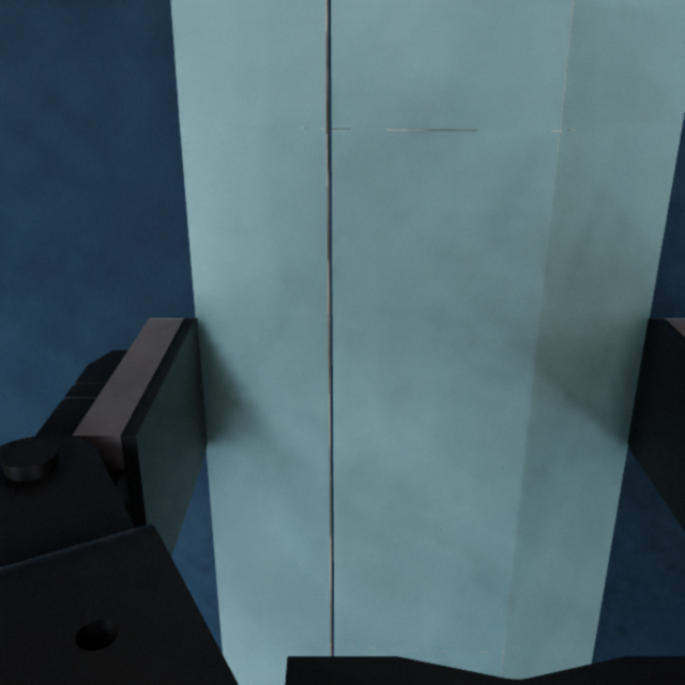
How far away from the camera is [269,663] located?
133 mm

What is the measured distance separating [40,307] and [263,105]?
0.436ft

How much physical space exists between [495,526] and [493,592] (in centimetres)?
1.2

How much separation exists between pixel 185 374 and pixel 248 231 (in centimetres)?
2.1

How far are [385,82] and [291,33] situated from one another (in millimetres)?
13

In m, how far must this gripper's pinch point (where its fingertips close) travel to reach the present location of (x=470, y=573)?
0.031

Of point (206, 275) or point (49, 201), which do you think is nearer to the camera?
point (206, 275)

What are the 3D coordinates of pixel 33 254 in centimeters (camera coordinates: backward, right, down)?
(-20.0, -8.0, -2.3)

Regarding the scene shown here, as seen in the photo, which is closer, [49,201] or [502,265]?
[502,265]

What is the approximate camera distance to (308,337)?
105mm

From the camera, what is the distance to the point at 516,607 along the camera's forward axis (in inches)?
4.78

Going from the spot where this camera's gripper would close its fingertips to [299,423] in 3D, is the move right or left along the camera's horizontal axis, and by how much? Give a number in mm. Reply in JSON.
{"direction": "left", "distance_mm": 18}

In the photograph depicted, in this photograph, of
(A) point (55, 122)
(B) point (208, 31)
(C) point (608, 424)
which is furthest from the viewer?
(A) point (55, 122)

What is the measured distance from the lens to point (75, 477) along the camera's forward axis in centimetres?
7.0

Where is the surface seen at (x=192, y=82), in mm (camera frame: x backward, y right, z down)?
(-98, -19, -33)

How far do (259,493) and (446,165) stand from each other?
2.27 inches

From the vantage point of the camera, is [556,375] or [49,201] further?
[49,201]

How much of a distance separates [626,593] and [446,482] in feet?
0.524

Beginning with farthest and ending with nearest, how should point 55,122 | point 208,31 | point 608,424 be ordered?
1. point 55,122
2. point 608,424
3. point 208,31

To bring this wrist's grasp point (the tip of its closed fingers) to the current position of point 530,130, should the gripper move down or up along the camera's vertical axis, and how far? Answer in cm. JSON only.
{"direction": "up", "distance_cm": 3.1}

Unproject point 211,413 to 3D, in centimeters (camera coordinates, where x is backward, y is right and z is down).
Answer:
(-11.7, -2.0, 1.1)

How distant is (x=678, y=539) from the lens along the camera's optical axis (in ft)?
0.762

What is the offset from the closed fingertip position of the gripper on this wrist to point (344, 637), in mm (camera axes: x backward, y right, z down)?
(-8, -11, 42)

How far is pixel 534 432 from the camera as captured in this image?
0.357ft

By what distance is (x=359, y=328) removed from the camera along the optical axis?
0.339ft

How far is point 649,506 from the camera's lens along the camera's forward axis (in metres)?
0.228

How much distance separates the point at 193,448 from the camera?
10.8cm
